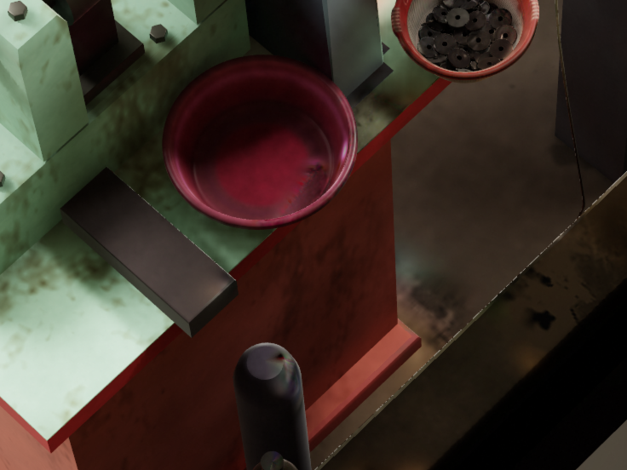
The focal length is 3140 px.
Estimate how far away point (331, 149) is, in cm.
414.4
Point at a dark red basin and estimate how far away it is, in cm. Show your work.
Pixel: (276, 125)
Opposite edges: (161, 142), (357, 142)
Size in the image = 357 - 161 = 196 px
Actual size ≈ 25.4 cm
Depth = focal length * actual size / size in the image = 3140 * 25.4 / 196 = 406.9 cm
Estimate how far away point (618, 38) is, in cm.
455.5
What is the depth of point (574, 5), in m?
4.590
